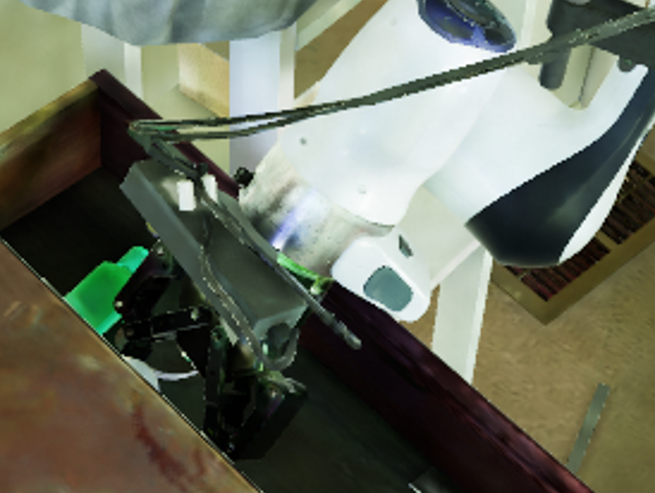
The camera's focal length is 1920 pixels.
Question: how far away is pixel (x=627, y=288) from the camera in this shot
I need it in feet. Round it. Number only.
Answer: 7

Question: Answer this for the image: pixel (x=565, y=367) closer to the camera than pixel (x=115, y=151)?
Answer: No

Question: how far pixel (x=381, y=367) from the flat grey strip near (x=605, y=388)
I need it in feet. Round it. Number only.
Answer: 3

Question: From where the camera stands, is pixel (x=381, y=367) or the flat grey strip near (x=605, y=388) closer?
Answer: pixel (x=381, y=367)

Question: What is the distance between the camera and pixel (x=503, y=173)? I need it in feet. Round it. Number only.
Answer: 4

